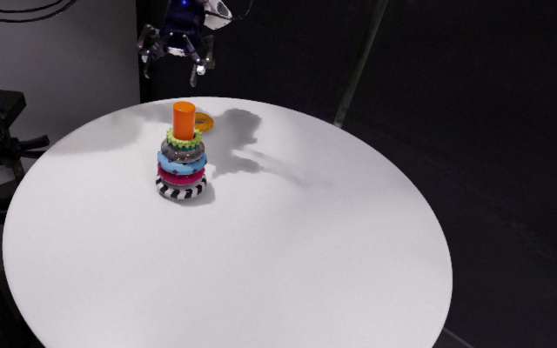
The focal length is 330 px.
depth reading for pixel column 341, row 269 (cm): 63.0
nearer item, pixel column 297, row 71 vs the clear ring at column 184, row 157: clear ring at column 184, row 157
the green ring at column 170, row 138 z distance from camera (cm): 62.2
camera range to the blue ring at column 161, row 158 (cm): 64.9
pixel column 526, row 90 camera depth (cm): 119.4
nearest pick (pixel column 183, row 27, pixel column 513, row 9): pixel column 183, row 27
